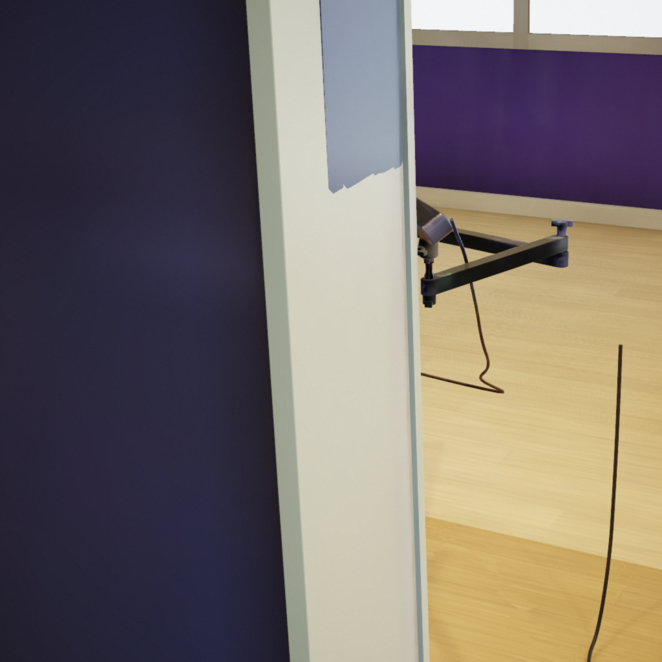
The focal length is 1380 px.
Along the viewing direction, how far away is the point at (x=345, y=188), in cm? Roughly is fine. Answer in JSON. -> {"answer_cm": 101}
What distance separates the point at (x=265, y=565) from the point at (x=599, y=637), in cm? Roughly is fine. Answer in JSON. -> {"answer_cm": 204}
Need to know the nearer one: the point at (x=171, y=303) or the point at (x=599, y=637). Answer in JSON. -> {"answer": "point at (x=171, y=303)"}
Which is the far one, the point at (x=236, y=417) or the point at (x=478, y=611)? Answer in JSON. -> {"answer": "point at (x=478, y=611)"}
What's the distance from my viewpoint to the point at (x=617, y=651), in cm? Roughly is fine. Answer in JSON. -> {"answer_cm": 296}
The point at (x=265, y=565): less than 49 cm from camera? Answer in JSON. -> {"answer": false}
Now find how far the point at (x=236, y=417) is from the point at (x=617, y=651). I need it in cm. Roughly is fine. Answer in JSON. -> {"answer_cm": 208}
